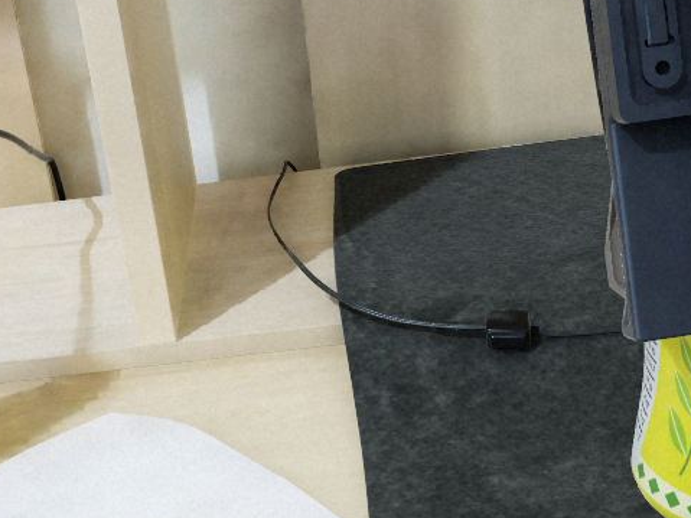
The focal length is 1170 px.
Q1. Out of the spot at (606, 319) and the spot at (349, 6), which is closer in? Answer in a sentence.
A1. Between the spot at (349, 6) and the spot at (606, 319), the nearer to the camera turns out to be the spot at (606, 319).

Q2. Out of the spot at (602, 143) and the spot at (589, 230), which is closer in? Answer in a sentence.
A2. Between the spot at (589, 230) and the spot at (602, 143), the nearer to the camera turns out to be the spot at (589, 230).

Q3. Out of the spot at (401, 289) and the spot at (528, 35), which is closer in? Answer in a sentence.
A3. Between the spot at (528, 35) and the spot at (401, 289), the nearer to the camera turns out to be the spot at (401, 289).

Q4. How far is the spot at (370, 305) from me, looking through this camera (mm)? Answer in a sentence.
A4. The spot at (370, 305) is at a depth of 612 mm.

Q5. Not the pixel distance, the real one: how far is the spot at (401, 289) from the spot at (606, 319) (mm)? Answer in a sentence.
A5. The real-world distance between the spot at (401, 289) and the spot at (606, 319) is approximately 105 mm.

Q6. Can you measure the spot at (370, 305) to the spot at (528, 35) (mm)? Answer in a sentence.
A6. The spot at (370, 305) and the spot at (528, 35) are 279 mm apart.

